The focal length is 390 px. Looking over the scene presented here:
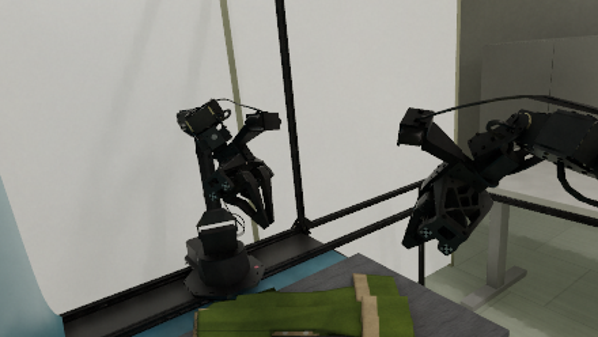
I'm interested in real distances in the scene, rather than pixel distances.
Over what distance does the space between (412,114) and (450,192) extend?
103 millimetres

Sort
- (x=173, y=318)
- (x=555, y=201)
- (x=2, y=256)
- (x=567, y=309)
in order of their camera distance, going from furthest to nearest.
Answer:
(x=567, y=309) → (x=555, y=201) → (x=173, y=318) → (x=2, y=256)

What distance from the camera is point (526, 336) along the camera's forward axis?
176.0 centimetres

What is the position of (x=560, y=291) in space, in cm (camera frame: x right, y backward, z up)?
(135.0, -203.8, -63.6)

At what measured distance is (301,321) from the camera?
2.276 feet

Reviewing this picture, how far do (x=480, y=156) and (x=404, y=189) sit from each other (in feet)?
3.713

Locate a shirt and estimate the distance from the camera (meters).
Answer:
[385, 307], 0.688 meters

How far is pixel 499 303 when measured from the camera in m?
1.990

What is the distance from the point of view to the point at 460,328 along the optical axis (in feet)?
2.165

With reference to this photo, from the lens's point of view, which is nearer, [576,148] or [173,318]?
[576,148]

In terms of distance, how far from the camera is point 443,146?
464 millimetres

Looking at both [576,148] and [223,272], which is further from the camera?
[223,272]

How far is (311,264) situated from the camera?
1.108m

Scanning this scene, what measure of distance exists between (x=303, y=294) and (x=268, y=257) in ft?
1.312

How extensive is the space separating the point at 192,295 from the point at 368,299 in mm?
513

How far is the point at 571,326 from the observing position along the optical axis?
1.791 meters

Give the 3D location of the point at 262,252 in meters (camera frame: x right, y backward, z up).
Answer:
(-0.111, -1.208, -0.257)

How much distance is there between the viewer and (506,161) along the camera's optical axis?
0.443m
